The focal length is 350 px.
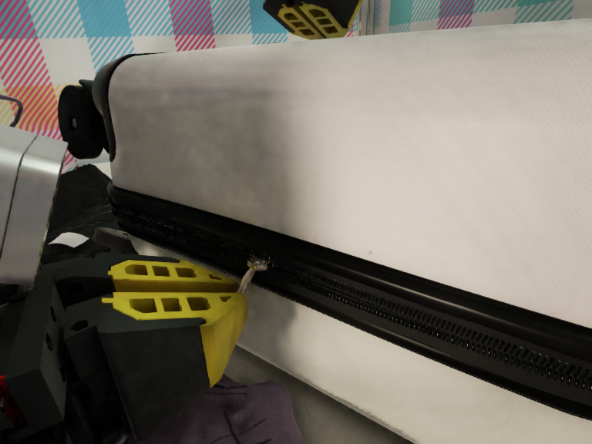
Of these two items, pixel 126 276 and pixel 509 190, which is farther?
pixel 126 276

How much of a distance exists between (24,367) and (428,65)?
0.156 m

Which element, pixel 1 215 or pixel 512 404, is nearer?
pixel 1 215

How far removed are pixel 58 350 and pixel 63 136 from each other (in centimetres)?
23.1

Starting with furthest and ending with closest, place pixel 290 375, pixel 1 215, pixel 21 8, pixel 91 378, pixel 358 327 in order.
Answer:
pixel 21 8, pixel 290 375, pixel 358 327, pixel 91 378, pixel 1 215

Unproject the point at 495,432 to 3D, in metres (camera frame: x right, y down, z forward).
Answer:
(0.082, 0.087, 0.145)

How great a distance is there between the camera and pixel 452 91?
110mm

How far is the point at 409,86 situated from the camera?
0.386ft

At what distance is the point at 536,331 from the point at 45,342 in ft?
0.522

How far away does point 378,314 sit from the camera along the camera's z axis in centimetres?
14.9

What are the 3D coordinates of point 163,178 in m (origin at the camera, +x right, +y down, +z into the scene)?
(-0.082, -0.027, 0.217)

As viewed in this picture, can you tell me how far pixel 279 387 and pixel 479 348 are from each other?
0.125 m

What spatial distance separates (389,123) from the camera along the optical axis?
0.404 feet

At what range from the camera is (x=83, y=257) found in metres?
0.162

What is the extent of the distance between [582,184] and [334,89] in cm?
8.4

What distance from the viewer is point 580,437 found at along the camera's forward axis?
0.410ft

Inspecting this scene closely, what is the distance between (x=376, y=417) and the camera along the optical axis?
0.618 feet

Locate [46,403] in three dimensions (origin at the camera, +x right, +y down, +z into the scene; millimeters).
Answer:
(-77, 56, 109)

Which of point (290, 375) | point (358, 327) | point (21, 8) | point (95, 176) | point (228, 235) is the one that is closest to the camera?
point (358, 327)

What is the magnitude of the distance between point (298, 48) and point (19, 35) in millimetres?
829

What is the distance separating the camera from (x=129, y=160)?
0.770 feet

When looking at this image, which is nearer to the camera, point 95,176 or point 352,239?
point 352,239

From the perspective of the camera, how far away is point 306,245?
16.4 cm
